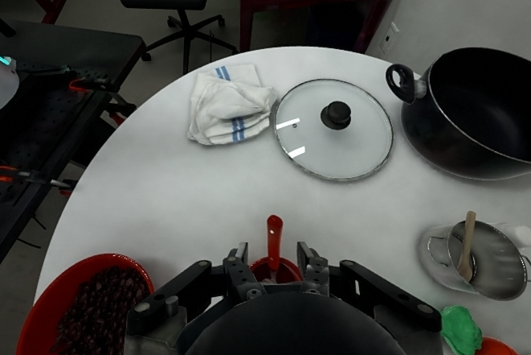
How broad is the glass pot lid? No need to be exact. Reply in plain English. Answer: I'd estimate 25 centimeters.
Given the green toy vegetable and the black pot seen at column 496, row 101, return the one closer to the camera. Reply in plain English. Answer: The green toy vegetable, it seems.
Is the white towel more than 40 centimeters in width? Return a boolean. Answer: False
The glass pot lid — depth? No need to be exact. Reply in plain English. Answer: Approximately 39 centimeters.
